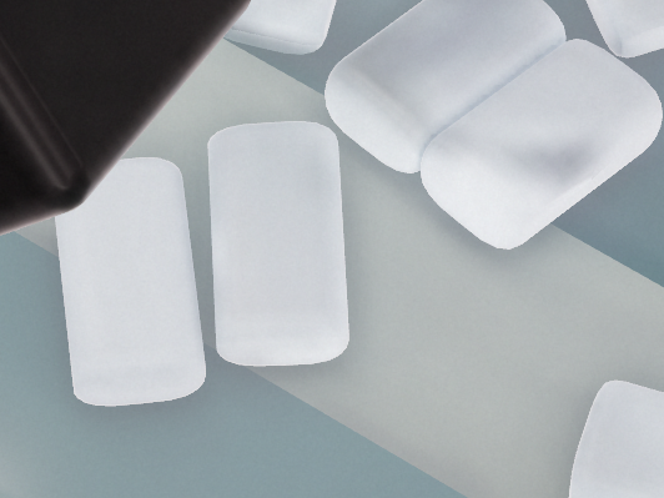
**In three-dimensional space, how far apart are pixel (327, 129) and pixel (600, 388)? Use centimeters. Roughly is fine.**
5cm

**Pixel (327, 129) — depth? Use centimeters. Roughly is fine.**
68cm

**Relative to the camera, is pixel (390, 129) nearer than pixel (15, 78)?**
No

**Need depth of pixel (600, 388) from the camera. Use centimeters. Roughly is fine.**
67cm

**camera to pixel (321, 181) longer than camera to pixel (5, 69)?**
Yes

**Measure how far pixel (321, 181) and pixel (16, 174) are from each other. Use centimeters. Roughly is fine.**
23cm

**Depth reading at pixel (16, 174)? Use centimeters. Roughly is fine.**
45cm

